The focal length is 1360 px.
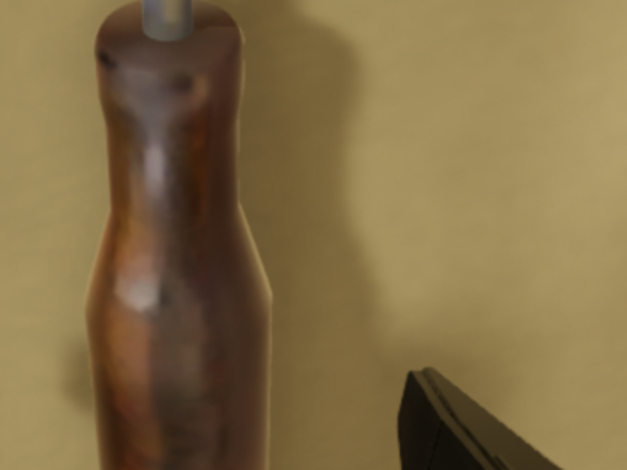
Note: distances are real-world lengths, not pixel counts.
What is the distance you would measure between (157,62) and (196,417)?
4.2 cm

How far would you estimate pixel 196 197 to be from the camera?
133 millimetres

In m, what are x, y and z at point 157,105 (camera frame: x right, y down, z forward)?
(-0.014, -0.012, 0.125)

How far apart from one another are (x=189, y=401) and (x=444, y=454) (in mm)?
29

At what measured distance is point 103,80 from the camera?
127 mm

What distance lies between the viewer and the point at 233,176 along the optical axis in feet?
0.446

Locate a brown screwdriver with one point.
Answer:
(194, 339)

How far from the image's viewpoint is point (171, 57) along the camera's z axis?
124 mm

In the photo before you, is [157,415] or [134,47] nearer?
[134,47]

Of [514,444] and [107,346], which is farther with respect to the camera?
[107,346]

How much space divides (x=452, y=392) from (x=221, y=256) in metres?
0.027

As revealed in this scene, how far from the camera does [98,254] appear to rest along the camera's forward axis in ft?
0.469

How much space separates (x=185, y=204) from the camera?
5.23 inches

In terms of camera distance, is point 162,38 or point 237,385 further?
point 237,385

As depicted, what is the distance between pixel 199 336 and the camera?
0.140 metres

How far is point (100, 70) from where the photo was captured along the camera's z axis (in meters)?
0.127

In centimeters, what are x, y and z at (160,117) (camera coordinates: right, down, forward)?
(-1.4, -1.1, 12.6)
